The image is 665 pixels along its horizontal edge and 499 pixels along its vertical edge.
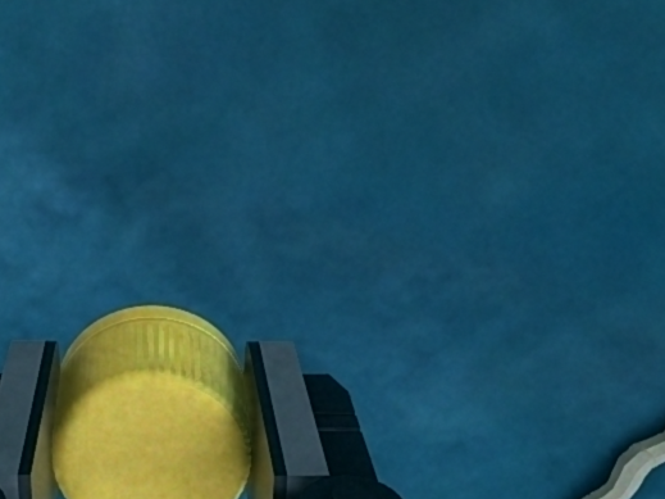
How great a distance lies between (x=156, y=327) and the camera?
0.16 m

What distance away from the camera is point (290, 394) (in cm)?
15.2

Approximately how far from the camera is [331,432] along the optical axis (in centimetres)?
15.1

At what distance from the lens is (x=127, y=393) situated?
15.0 cm

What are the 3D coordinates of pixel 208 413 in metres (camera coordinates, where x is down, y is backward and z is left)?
(0.022, -0.153, 0.017)

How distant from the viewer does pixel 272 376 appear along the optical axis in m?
0.16

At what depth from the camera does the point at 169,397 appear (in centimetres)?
15.1

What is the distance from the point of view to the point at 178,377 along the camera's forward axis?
15.1 centimetres

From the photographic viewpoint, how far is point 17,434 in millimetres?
137

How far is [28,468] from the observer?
0.13m
